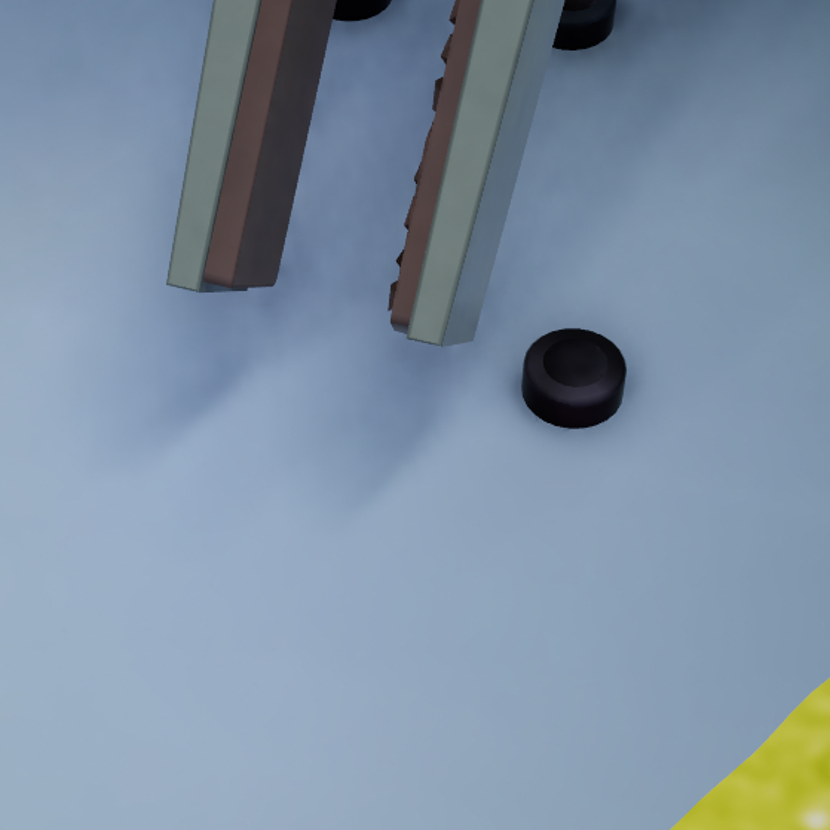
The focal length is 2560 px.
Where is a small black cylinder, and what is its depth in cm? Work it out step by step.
Pixel: (581, 389)
Opposite edges: (522, 373), (624, 383)
Size in pixels = √((624 − 522)² + (383 − 373)²) = 102 px
Real size ≈ 1.1 cm
Depth = focal length × real size / size in pixels = 2560 × 1.1 / 102 = 27.6 cm
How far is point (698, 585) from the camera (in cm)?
25.9
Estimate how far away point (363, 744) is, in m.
0.250
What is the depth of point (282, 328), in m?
0.285
